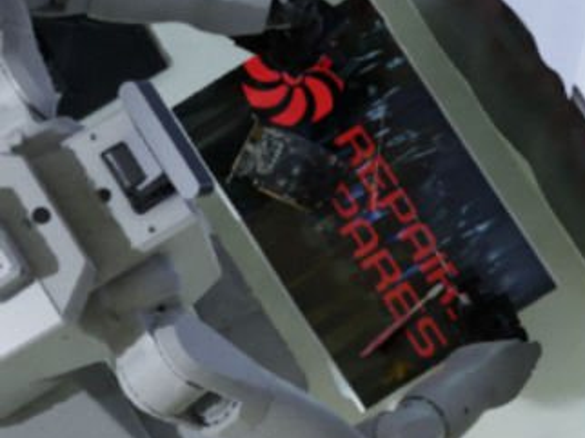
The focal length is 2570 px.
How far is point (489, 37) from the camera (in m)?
4.12
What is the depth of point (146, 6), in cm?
390.1
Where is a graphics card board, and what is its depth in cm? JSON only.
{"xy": [264, 160], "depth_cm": 435.3}
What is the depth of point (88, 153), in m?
3.39
